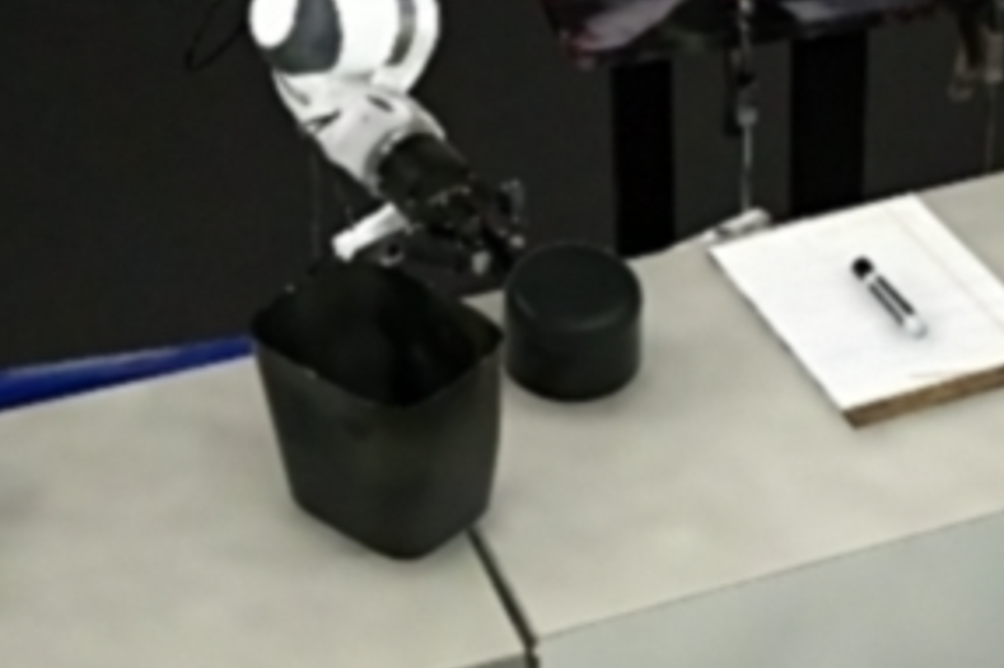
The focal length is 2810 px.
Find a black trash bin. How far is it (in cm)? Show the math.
Pixel: (400, 459)
Edges: (356, 259), (431, 552)
Span in pixels = √((431 − 356)² + (552 − 259)²) = 302 px
Physical span ≈ 25.0 cm
Distance from the camera = focal length × physical span / span in pixels = 2810 × 25.0 / 302 = 232.6 cm
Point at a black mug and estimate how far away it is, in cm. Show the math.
Pixel: (564, 309)
Edges: (571, 241), (571, 401)
Span in pixels = 401 − 241 = 160 px
Physical span ≈ 13.8 cm
Distance from the camera = focal length × physical span / span in pixels = 2810 × 13.8 / 160 = 242.4 cm
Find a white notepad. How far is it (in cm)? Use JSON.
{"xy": [967, 354], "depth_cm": 243.5}
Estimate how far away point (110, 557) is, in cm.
226.4
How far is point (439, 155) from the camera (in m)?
2.52
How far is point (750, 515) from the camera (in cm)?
227.6
